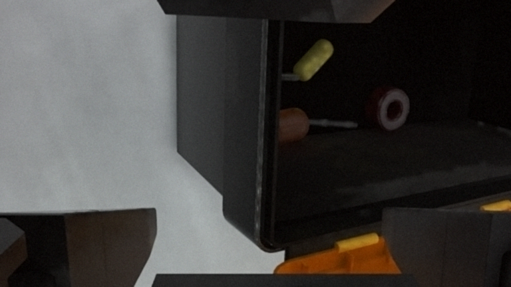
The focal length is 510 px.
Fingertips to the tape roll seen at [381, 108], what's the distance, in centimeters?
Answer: 27.8 centimeters, roughly.
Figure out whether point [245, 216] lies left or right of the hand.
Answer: Pretty sure it's left.
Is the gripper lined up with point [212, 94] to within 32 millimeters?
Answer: no
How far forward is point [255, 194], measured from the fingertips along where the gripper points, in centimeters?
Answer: That'd be 4.9 centimeters.
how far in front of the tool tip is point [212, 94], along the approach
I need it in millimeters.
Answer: Close to 117 millimeters.
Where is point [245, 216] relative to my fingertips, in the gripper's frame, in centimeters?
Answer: Move 1.1 centimeters to the left, 2.3 centimeters down and 5.7 centimeters forward.
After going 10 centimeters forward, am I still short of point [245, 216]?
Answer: no
